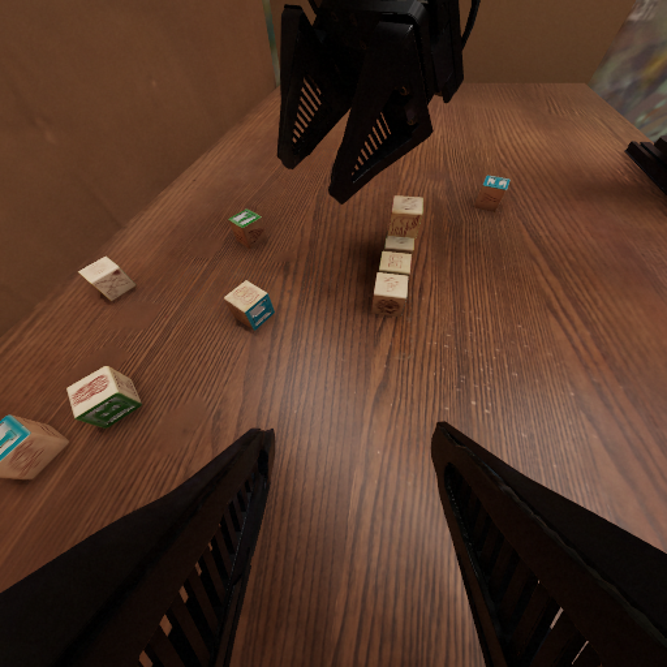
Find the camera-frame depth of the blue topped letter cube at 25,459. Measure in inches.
6.9 in
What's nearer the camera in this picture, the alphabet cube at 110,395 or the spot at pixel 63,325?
the alphabet cube at 110,395
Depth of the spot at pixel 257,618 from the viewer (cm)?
14.1 cm
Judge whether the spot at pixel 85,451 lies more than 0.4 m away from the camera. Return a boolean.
false
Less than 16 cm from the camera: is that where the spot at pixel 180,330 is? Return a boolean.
false
